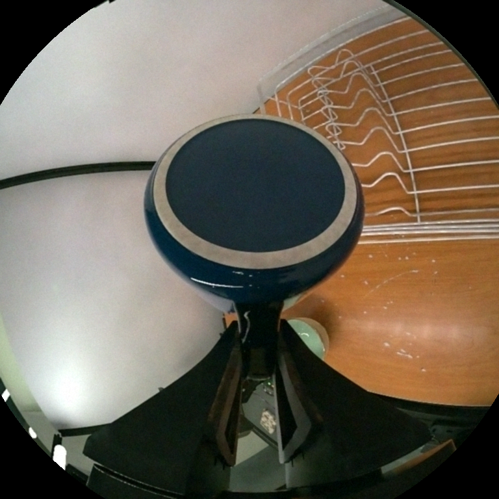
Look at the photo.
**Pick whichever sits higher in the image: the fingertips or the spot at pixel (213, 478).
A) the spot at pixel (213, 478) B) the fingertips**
B

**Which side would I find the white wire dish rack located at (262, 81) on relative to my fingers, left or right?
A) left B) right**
B

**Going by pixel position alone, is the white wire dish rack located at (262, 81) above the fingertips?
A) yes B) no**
A

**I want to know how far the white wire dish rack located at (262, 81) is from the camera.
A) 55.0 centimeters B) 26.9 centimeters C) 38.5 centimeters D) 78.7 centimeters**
B

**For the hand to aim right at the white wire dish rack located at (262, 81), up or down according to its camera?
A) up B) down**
A

